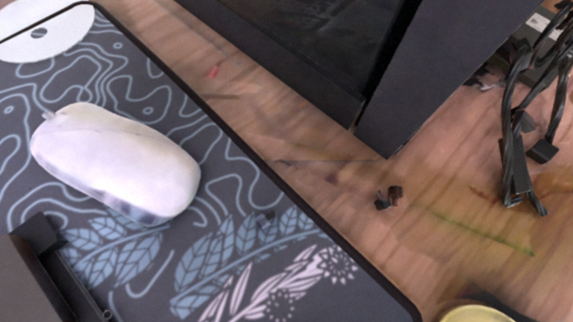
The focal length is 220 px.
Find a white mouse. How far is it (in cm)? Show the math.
Position in the image: (155, 168)
Endpoints: (94, 198), (136, 122)
Span in the image = sqrt((136 - 94)^2 + (198 - 122)^2) = 87 px
Physical span: about 5.4 cm
Distance = focal length * physical span / span in the image = 220 * 5.4 / 87 = 13.7 cm
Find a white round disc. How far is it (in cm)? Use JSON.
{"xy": [55, 44], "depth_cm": 20.3}
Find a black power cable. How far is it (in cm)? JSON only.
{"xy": [517, 164], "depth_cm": 15.8}
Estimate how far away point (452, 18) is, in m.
0.09
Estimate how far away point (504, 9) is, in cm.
7.7
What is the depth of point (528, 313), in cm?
14.5
